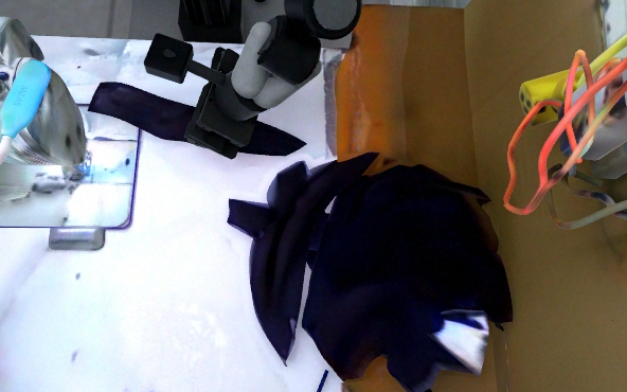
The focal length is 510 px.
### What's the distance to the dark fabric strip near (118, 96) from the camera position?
around 74.5 centimeters

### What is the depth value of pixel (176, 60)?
around 56.2 centimeters

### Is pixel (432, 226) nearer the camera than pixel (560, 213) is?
no

